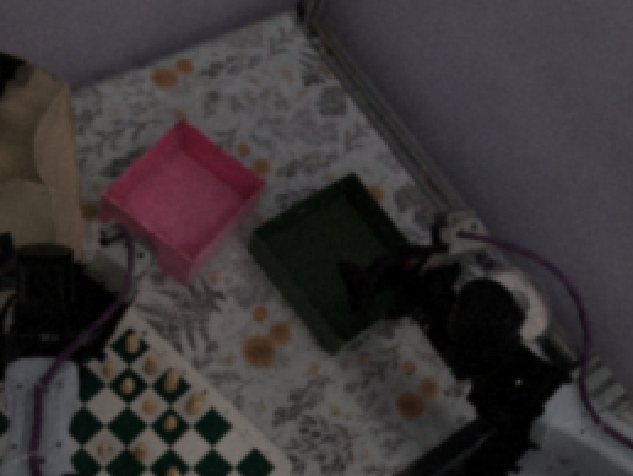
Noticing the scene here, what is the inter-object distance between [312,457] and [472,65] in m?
0.611

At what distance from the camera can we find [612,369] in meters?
1.279

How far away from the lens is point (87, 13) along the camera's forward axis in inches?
46.07

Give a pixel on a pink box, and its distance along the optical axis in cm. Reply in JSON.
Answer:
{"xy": [204, 195], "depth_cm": 120.3}

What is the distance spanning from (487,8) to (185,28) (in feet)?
1.544

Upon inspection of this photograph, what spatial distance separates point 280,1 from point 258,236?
0.518 m

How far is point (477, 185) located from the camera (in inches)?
53.27

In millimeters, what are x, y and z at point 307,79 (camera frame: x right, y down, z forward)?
(-13, -249, 1354)

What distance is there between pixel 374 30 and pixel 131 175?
1.647ft

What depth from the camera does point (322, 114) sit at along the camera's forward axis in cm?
133.0

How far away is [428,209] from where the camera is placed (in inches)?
51.06

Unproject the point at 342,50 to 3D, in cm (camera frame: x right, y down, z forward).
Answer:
(4.4, -31.5, 144.4)

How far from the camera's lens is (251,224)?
3.957 ft

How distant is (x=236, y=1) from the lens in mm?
1375

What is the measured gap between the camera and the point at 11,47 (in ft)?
3.707
